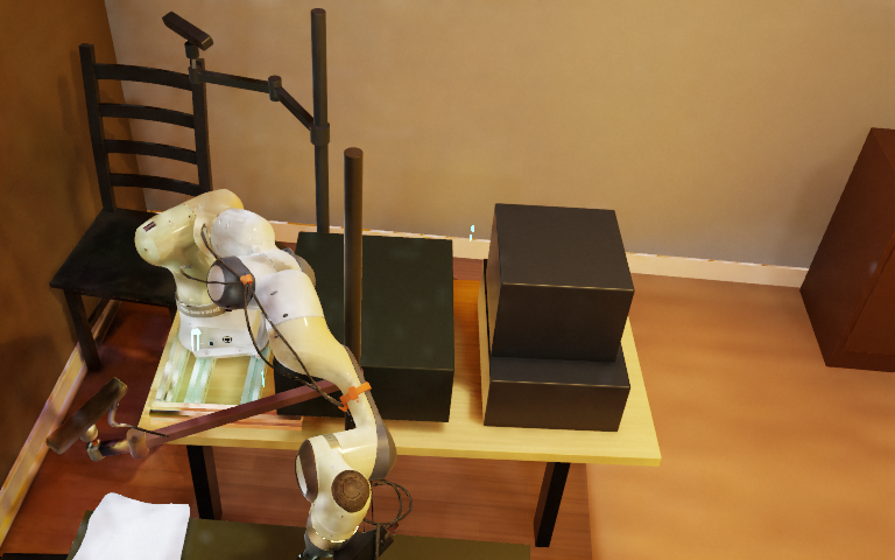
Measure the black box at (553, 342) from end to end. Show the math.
True size ≈ 52.7 cm
Edges: (550, 429), (560, 206)
Size in the image = √((560 - 550)² + (429 - 206)²) = 223 px
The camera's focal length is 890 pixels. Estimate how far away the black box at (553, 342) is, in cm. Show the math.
Depth = focal length · true size / size in the image = 890 · 52.7 / 223 = 210.3 cm
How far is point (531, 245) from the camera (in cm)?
201.6
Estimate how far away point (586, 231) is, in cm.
207.1
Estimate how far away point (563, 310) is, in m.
1.96
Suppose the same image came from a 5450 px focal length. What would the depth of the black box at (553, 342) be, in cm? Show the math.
Depth = focal length · true size / size in the image = 5450 · 52.7 / 223 = 1288.0 cm
